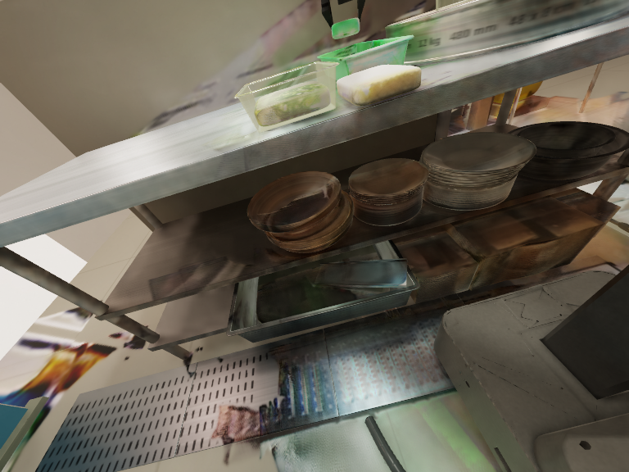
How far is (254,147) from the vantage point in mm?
355

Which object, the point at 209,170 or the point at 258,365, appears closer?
the point at 209,170

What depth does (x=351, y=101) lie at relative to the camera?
36.7 cm

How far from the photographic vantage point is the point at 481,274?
635mm

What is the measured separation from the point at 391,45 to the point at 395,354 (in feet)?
3.006

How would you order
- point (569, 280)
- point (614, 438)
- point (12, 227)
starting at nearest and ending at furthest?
point (614, 438)
point (12, 227)
point (569, 280)

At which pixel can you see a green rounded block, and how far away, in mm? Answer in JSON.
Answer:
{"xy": [350, 25], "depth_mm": 569}

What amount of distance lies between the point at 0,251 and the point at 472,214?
1242mm

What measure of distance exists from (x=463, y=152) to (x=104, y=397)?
1712 mm

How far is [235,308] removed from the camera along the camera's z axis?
0.710 meters

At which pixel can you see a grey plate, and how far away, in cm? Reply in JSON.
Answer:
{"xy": [519, 150], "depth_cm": 54.6}

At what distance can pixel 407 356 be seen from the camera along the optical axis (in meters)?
0.771

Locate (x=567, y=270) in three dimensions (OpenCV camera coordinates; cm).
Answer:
(102.1, 14.1, 85.2)

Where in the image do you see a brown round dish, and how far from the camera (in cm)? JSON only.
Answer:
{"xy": [284, 200], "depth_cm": 69.5}

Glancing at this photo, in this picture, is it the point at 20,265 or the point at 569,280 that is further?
the point at 569,280

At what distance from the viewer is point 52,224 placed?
389mm

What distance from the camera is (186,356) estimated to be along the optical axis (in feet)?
3.172

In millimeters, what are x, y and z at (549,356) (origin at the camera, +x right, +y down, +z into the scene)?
(553, 282, 495)

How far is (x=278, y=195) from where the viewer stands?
0.706 meters

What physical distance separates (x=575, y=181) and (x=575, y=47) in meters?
0.473
